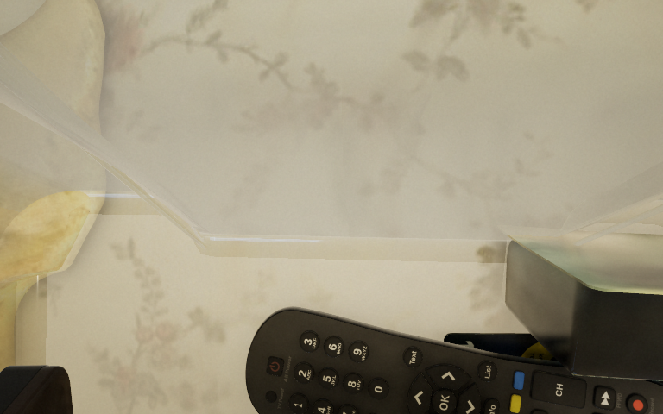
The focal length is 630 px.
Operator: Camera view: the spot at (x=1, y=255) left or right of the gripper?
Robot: left
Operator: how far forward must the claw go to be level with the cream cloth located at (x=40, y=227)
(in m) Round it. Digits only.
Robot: 0.18
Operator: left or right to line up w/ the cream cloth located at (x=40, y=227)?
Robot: left
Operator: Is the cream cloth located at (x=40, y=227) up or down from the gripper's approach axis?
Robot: down
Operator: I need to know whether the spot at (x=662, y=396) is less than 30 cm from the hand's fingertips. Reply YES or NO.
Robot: YES
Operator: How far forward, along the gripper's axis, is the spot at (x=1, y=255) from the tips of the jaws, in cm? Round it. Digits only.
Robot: 17
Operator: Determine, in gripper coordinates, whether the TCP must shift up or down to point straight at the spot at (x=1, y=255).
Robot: down
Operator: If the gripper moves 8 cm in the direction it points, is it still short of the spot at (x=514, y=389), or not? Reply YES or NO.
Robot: YES
